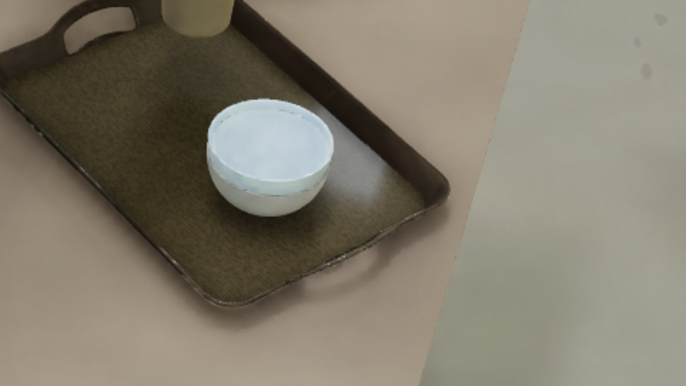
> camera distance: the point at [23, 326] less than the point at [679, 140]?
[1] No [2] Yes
[2] Yes
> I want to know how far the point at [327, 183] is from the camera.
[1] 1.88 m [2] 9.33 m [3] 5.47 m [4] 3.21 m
[1] 1.88 m
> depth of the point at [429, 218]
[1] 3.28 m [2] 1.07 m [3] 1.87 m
[3] 1.87 m
